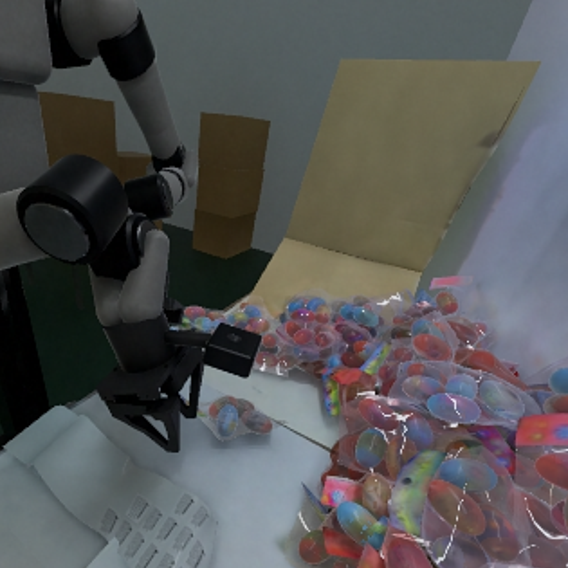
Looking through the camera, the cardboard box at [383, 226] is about 82.8 cm away.
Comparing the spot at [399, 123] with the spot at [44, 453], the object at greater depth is the spot at [399, 123].
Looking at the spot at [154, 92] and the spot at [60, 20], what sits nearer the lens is the spot at [60, 20].
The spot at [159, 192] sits 47.6 cm from the camera.
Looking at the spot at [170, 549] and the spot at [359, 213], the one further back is the spot at [359, 213].
